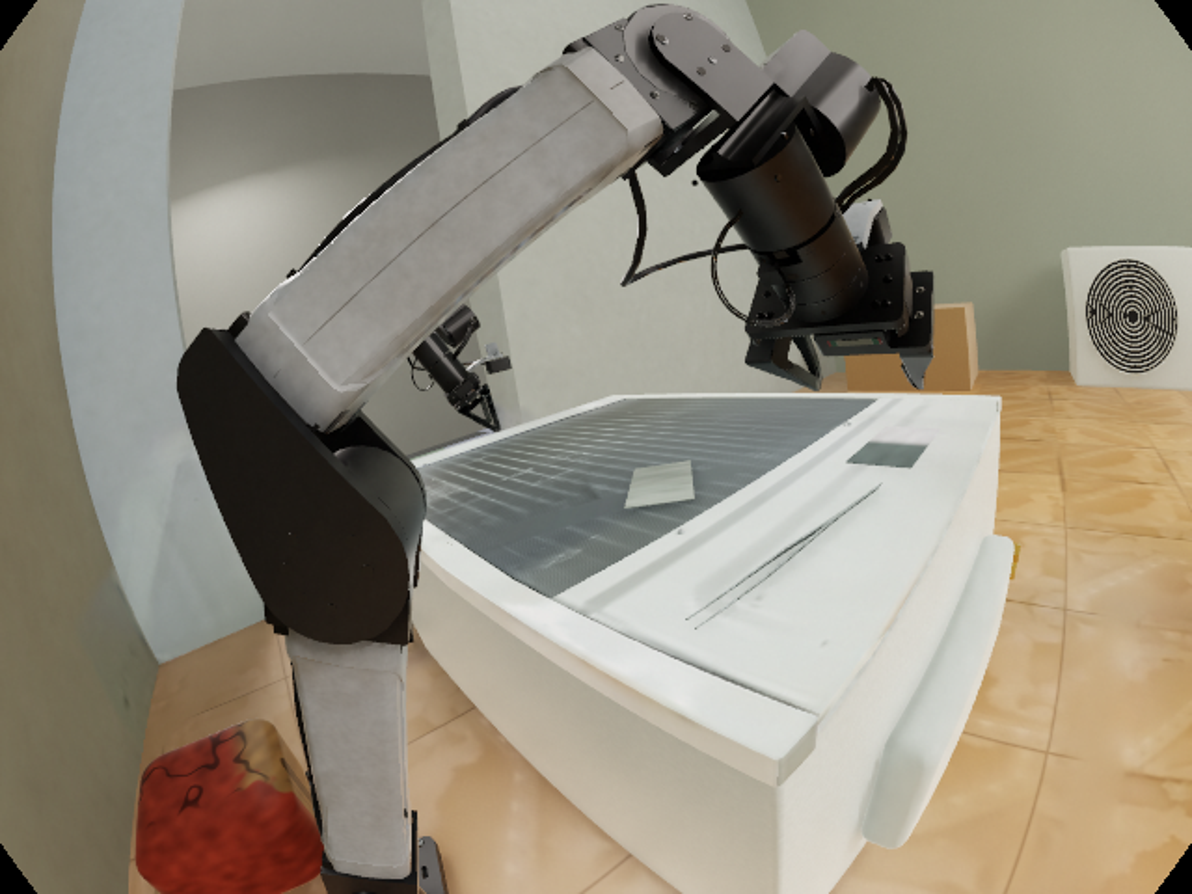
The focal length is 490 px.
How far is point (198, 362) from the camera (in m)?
0.129
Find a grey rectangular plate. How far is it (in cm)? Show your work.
Position in the image: (641, 488)
Endpoints: (629, 488), (692, 479)
Size in pixels = sqrt((692 - 629)^2 + (488 - 479)^2) = 64 px
Real size ≈ 5.0 cm
Distance = focal length * real size / size in pixels = 490 * 5.0 / 64 = 38.3 cm
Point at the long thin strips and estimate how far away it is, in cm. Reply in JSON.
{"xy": [809, 535], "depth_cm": 24.7}
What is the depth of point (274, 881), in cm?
26.3
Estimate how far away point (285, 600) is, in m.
0.150
